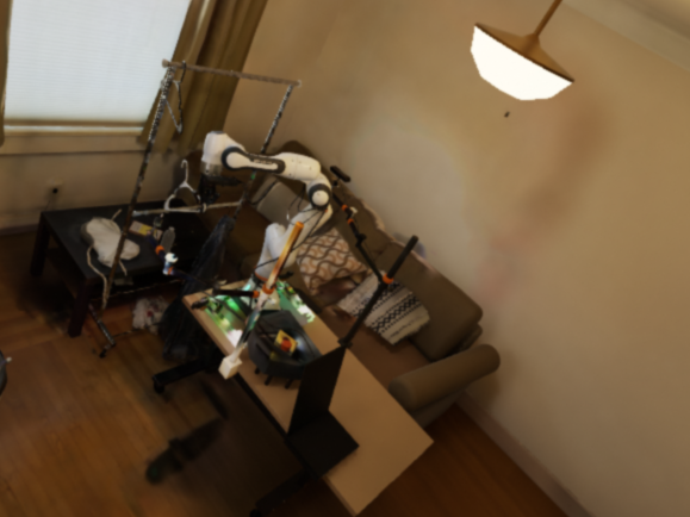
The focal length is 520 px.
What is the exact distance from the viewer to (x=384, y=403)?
8.211ft

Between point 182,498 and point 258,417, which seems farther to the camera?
point 258,417

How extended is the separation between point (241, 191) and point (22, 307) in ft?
5.532

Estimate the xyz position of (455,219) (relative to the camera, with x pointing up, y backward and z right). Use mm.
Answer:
(273, -3661, 779)

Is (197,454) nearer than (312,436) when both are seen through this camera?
No

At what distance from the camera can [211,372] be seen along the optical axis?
121.28 inches

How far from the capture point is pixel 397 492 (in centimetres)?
305.2

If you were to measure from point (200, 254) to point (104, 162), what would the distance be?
3.597ft

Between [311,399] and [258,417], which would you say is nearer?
[311,399]

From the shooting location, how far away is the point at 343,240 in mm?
3556

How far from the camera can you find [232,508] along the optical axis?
99.60 inches

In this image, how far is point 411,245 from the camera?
234.8cm

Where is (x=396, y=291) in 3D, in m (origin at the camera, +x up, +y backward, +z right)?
(-0.209, -3.339, 0.329)

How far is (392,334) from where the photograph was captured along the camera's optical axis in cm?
320.5

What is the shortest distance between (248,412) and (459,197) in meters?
1.983

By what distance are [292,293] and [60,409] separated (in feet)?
4.098

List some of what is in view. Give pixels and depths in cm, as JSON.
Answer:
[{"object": "clothes rack", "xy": [94, 317], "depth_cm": 284.8}, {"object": "patterned pillow", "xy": [333, 262], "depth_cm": 339.9}]

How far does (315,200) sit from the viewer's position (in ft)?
7.279
